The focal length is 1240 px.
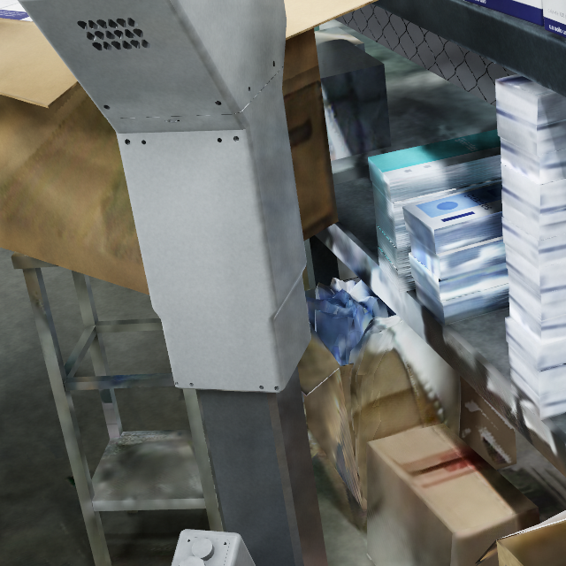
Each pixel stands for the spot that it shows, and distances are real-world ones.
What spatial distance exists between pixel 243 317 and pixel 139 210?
20.2cm

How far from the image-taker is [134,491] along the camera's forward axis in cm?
260.1

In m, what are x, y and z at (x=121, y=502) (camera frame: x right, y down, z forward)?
(-0.336, 0.457, 2.580)

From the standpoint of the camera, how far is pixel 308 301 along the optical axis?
286.1 centimetres

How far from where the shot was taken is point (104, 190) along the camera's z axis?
206.7 centimetres

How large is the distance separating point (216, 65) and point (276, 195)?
0.852 ft

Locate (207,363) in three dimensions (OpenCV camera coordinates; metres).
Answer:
(-0.106, 0.113, 1.732)

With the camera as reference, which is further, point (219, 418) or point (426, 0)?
point (426, 0)

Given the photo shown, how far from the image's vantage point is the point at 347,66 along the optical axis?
9.731ft

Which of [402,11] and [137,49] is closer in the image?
[137,49]

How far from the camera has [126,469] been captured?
2.68 meters

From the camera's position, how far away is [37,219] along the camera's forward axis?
225.1 cm

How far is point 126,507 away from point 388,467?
0.56 metres

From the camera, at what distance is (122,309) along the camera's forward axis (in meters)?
3.88

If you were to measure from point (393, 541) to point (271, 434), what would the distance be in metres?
0.81

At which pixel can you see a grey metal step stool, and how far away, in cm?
(134, 479), 263.9 cm

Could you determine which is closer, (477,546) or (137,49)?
(137,49)

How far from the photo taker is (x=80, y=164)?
81.98 inches
